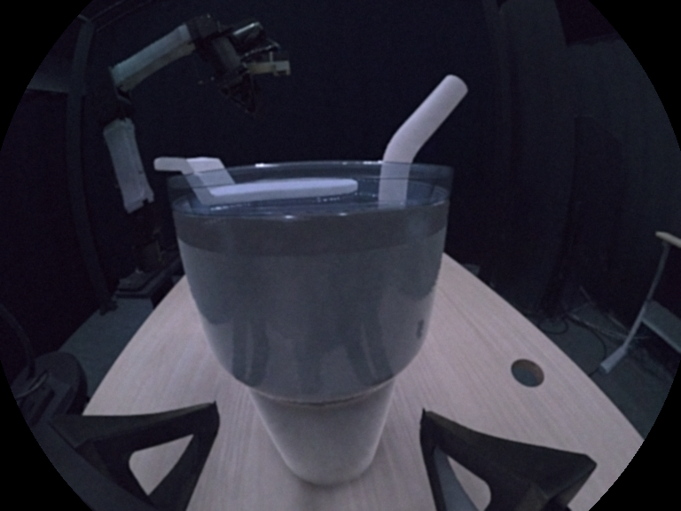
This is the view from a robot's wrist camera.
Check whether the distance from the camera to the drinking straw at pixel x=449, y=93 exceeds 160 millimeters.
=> No.
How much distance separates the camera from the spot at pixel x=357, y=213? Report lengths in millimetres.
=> About 45 millimeters.
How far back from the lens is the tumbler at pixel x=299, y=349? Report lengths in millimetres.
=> About 54 millimeters.
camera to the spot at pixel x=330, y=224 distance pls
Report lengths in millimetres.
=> About 44 millimeters.
